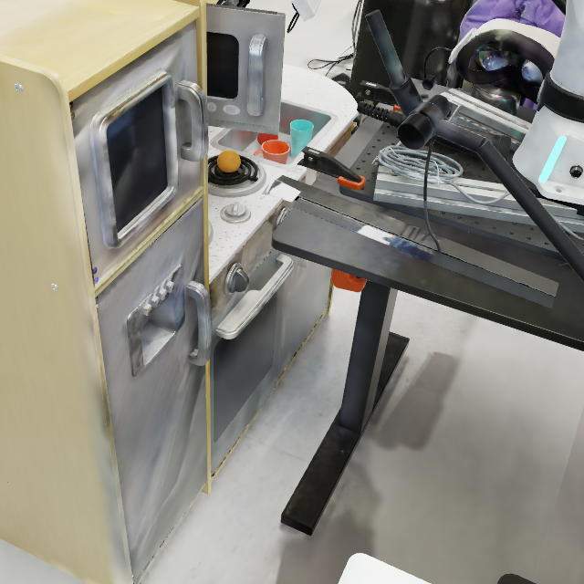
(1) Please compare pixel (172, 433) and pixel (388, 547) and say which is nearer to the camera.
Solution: Of pixel (172, 433) and pixel (388, 547), the one in front from the camera's view is pixel (172, 433).
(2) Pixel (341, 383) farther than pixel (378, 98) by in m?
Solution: The additional distance from the camera to pixel (341, 383), beyond pixel (378, 98), is 0.46 m.
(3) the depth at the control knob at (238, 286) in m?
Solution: The depth of the control knob at (238, 286) is 1.32 m.
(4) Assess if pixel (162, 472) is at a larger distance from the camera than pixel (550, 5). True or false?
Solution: False
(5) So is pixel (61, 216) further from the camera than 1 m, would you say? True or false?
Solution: False
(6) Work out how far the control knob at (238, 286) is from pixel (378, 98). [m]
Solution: The distance separating the control knob at (238, 286) and pixel (378, 98) is roughly 0.41 m.
